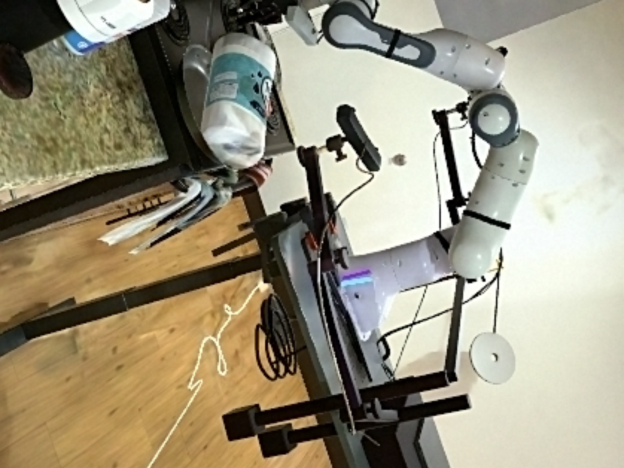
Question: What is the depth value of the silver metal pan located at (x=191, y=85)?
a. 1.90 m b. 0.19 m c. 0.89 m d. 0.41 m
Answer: a

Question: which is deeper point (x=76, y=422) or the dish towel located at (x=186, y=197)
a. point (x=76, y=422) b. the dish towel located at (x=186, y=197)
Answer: a

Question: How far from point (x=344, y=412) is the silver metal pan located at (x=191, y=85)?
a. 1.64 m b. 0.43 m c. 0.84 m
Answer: c

